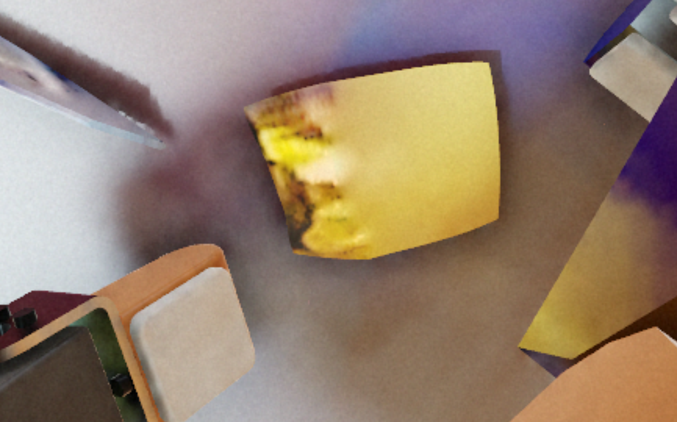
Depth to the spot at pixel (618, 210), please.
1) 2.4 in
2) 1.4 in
1)
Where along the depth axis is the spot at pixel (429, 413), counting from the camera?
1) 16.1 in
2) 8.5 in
2)
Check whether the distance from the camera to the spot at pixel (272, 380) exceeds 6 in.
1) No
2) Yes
2)
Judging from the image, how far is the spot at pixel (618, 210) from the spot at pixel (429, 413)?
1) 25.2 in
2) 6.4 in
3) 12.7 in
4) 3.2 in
2)
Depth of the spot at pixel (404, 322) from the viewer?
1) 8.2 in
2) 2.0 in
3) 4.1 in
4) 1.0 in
1)
